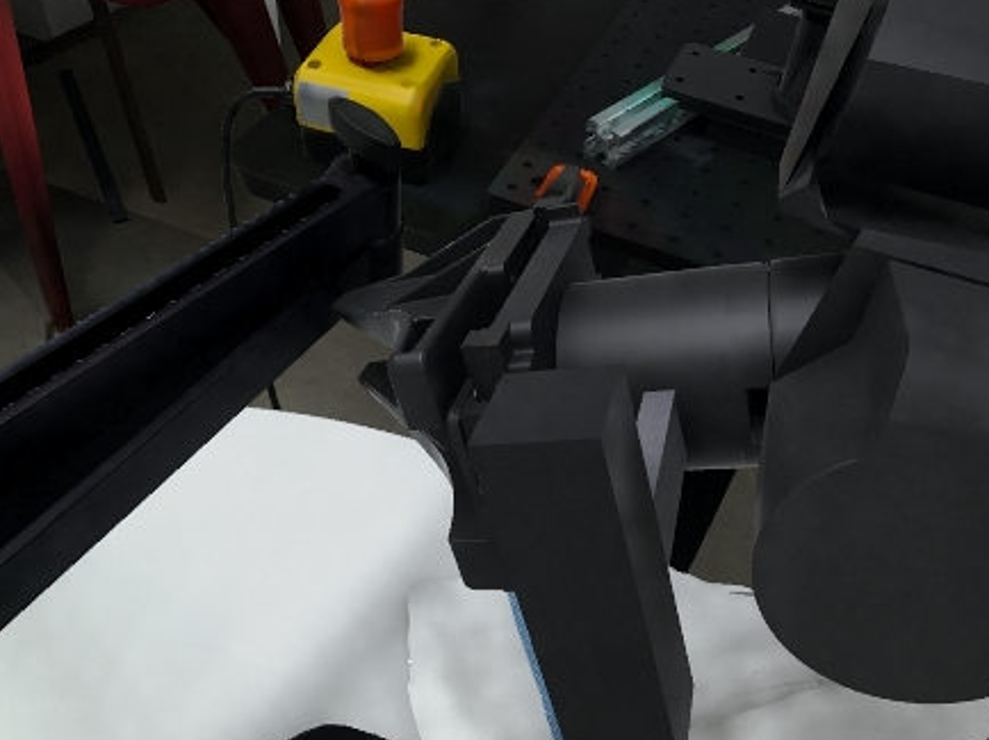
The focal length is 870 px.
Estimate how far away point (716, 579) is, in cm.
129.2
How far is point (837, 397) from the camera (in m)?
0.169
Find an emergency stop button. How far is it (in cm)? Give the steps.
Location: (368, 17)
Endpoints: (341, 17), (400, 17)
Size in the image = 400 - 341 = 59 px
True size ≈ 3.2 cm
Depth = focal length · true size / size in the image = 870 · 3.2 / 59 = 47.2 cm
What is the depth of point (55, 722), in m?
0.410
